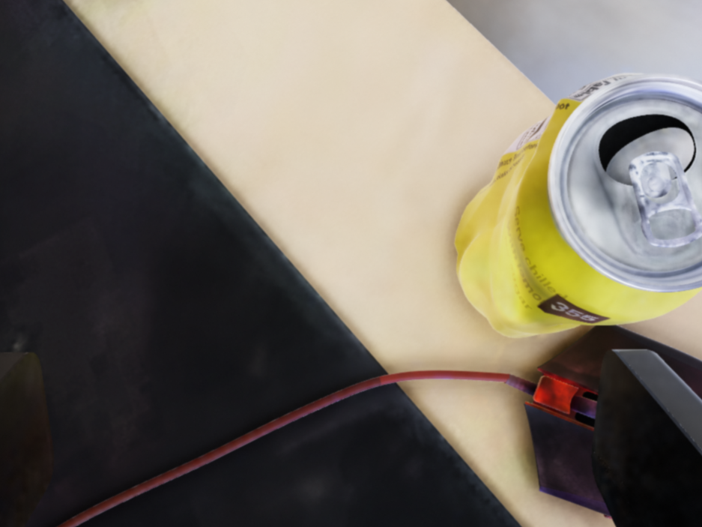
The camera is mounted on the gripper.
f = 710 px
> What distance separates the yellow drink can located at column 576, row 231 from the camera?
17.8 cm.
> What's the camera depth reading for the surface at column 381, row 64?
Around 30.0 cm.
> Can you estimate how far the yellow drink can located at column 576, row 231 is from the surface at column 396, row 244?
Roughly 11.9 cm.
